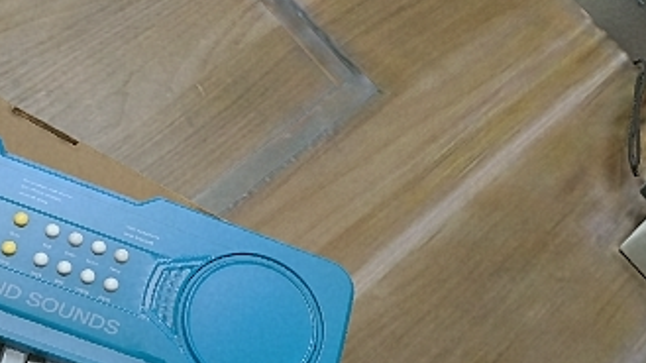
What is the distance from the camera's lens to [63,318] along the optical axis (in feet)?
1.617

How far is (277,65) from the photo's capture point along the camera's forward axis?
770mm

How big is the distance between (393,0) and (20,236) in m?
0.413

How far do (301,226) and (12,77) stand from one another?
0.658 ft

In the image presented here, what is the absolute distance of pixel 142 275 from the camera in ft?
1.683

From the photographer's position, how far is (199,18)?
76.5 cm

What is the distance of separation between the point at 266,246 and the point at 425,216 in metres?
0.234

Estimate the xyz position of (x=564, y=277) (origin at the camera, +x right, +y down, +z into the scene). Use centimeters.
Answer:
(16.3, 6.5, 77.1)

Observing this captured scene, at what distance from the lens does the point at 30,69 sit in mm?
700

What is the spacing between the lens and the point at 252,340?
516 millimetres

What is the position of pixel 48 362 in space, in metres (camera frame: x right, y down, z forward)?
(-0.120, 0.079, 0.492)

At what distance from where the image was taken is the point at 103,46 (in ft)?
2.385

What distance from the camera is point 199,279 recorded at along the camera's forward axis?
1.707 ft

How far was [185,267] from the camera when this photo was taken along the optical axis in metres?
0.522

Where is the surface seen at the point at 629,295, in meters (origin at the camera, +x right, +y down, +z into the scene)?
(0.209, 0.078, 0.784)
